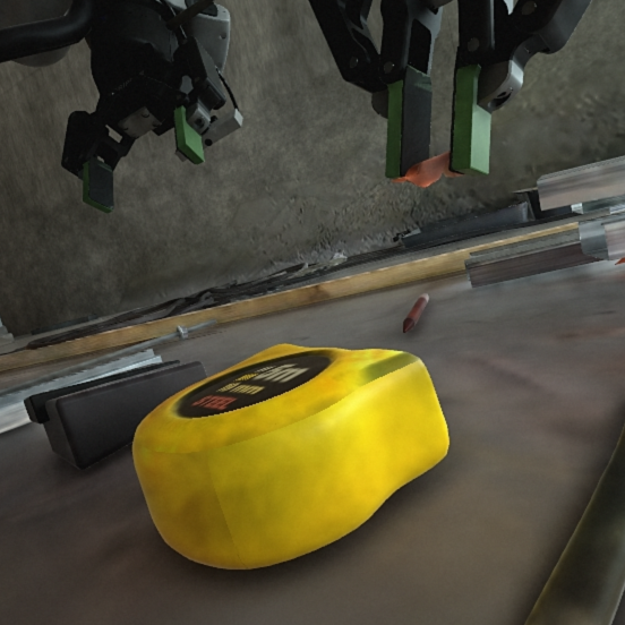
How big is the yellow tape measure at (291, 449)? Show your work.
Actual size: about 7.1 cm
Edge pixels: (151, 517), (432, 381)
Size in the image = sqrt((432 - 151)^2 + (517 - 381)^2) = 312 px
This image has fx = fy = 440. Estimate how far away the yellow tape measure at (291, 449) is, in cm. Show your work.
Depth = focal length * actual size / size in the image = 440 * 7.1 / 312 = 10.0 cm
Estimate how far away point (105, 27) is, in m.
0.365
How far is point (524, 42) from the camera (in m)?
0.160
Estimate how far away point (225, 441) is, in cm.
8.7
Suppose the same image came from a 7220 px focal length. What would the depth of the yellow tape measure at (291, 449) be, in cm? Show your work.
Depth = focal length * actual size / size in the image = 7220 * 7.1 / 312 = 164.3 cm
